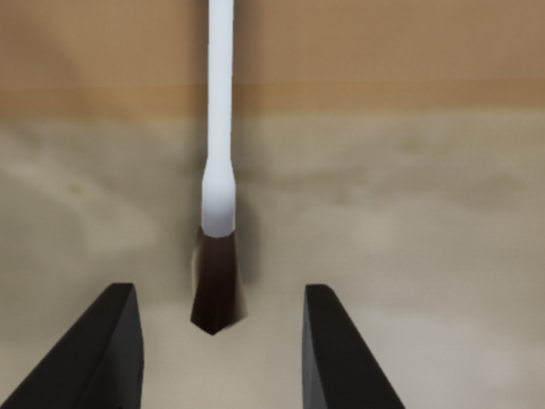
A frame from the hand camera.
1. What's the z-distance of the spot at x=211, y=58 from the camera?
The camera is 84 mm from the spot at x=211, y=58.
2. Tell me by how much the spot at x=73, y=247 is farther from the camera than the spot at x=93, y=372.
32 mm.
3. is the spot at x=33, y=132 closer than 70 mm to the camera
Answer yes or no.
no
4. How much is the distance from the spot at x=110, y=143 to the spot at x=211, y=58?
I get 20 mm.
5. Distance of the spot at x=100, y=216 from the lens?
Around 103 mm.
6. I'd like the distance from the camera to the spot at x=110, y=143.
About 95 mm from the camera.
